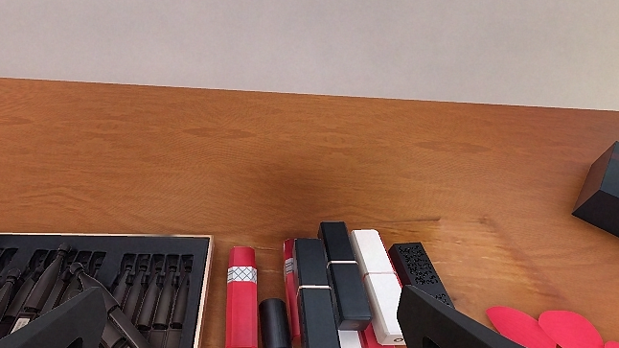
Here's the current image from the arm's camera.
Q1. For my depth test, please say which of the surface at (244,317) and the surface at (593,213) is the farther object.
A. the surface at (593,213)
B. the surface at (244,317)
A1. A

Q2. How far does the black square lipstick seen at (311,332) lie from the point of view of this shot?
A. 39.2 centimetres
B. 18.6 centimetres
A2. B

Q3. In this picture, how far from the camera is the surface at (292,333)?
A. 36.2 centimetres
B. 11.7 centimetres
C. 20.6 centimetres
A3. C

